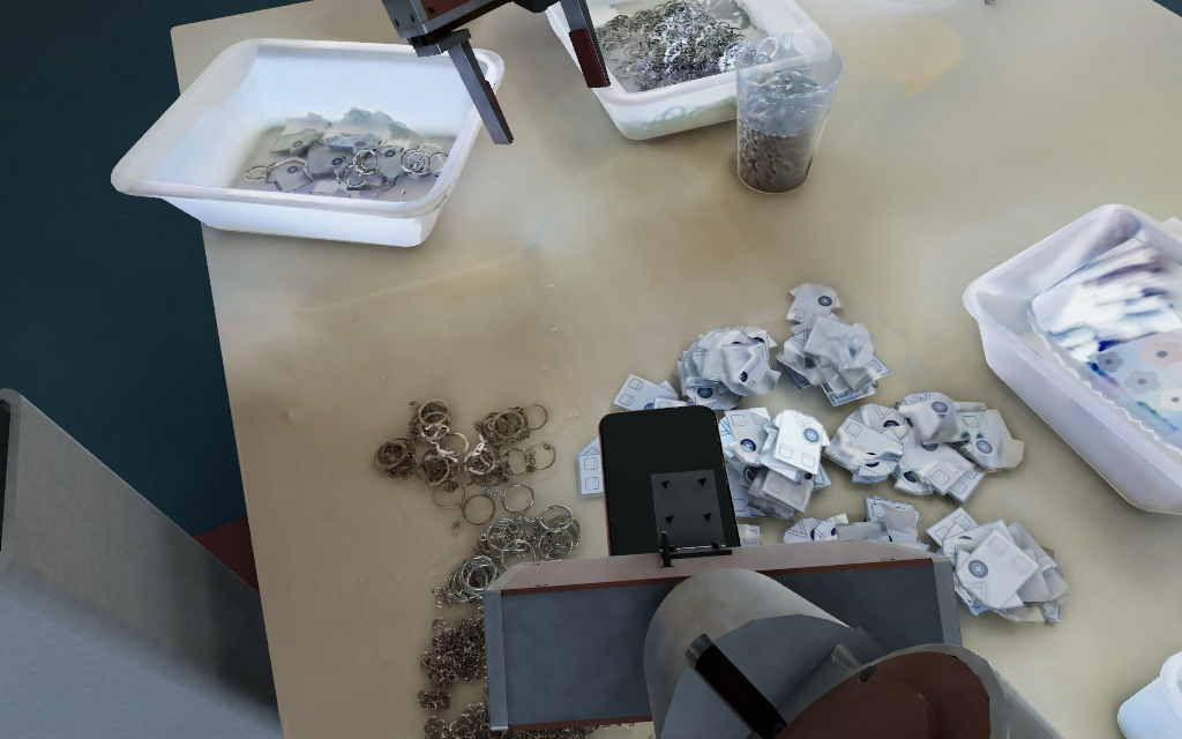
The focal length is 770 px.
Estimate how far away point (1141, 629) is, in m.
0.508
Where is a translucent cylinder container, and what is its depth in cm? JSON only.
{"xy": [778, 137], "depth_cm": 71.2}
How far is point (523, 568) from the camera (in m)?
0.307
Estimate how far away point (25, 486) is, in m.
0.460
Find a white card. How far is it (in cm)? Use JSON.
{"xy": [642, 390], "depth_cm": 64.1}
